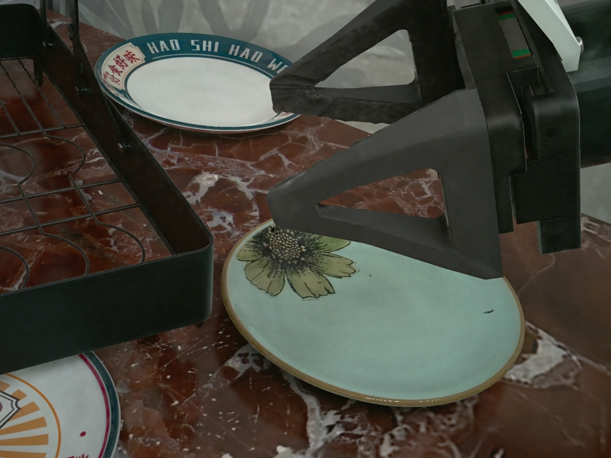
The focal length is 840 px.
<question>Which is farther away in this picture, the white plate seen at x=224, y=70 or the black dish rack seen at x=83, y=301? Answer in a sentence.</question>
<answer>It's the white plate.</answer>
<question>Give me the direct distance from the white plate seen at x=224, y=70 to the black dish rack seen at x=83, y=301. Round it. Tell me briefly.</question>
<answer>Approximately 46 cm.</answer>
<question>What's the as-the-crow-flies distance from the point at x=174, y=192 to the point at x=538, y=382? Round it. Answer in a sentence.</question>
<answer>That's roughly 26 cm.</answer>
